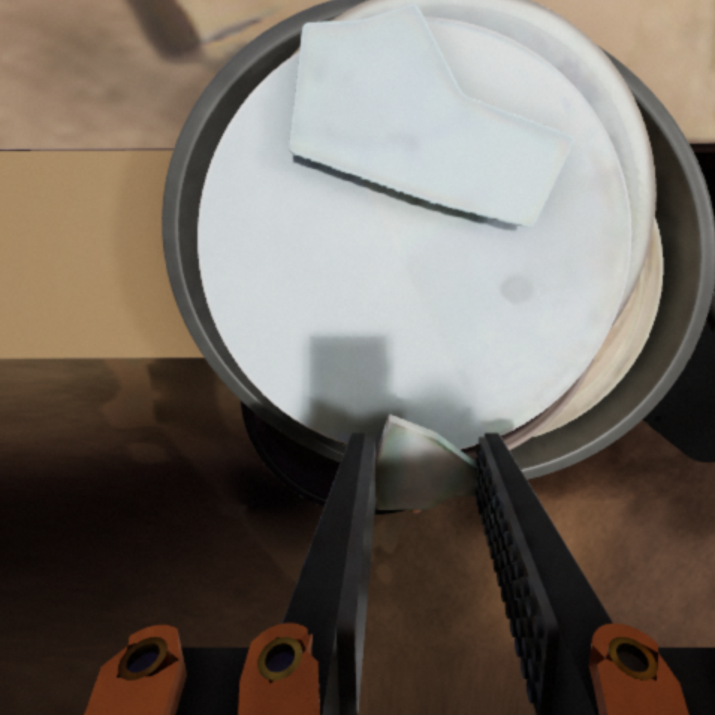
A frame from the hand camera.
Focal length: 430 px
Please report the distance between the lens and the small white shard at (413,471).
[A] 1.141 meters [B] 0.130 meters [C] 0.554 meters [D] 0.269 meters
B
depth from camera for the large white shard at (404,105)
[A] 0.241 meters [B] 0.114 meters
B
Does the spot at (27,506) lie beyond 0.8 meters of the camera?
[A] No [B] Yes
B
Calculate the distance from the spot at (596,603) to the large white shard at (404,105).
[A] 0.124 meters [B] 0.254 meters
A
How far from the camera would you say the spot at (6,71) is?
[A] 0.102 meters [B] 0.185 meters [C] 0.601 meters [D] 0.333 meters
B
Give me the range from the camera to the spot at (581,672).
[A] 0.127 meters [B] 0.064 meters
B
